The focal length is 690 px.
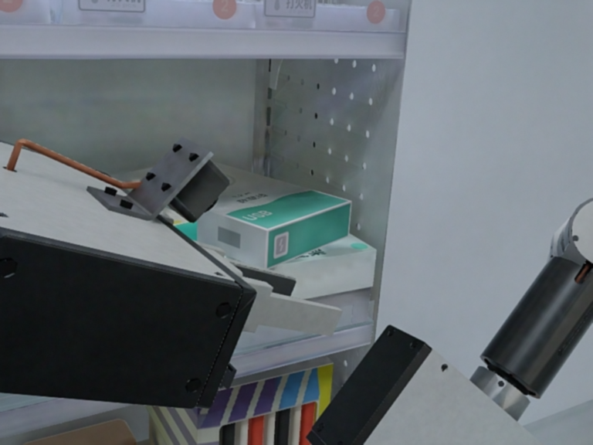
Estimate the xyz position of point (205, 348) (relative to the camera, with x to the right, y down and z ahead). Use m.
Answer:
(-0.029, 0.040, 0.220)

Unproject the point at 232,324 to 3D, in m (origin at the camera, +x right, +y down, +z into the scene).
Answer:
(-0.020, 0.033, 0.222)

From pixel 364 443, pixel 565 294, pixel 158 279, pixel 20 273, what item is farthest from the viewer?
pixel 565 294

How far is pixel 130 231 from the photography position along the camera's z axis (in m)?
0.23

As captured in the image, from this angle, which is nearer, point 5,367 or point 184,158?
point 5,367

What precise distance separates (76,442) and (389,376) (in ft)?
1.27

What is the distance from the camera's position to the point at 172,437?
0.58 metres

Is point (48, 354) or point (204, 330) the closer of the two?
point (48, 354)

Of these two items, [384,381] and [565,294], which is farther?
[565,294]

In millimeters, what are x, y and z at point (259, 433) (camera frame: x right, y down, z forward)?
(-30, 169, 555)

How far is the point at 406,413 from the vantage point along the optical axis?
0.37 metres

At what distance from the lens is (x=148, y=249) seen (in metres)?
0.22

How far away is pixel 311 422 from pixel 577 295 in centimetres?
26.0

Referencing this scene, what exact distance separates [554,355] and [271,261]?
19.0cm

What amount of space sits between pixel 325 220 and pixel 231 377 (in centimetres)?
29.2

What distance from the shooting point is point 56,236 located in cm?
19.2

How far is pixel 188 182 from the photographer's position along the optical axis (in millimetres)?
273

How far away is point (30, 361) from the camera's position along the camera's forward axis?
0.19 metres

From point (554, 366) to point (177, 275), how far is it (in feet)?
0.93

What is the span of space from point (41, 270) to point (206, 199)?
4.07 inches

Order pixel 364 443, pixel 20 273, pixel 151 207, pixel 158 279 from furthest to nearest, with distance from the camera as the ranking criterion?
pixel 364 443 → pixel 151 207 → pixel 158 279 → pixel 20 273

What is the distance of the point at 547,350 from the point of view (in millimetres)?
404

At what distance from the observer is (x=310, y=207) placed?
51.6cm
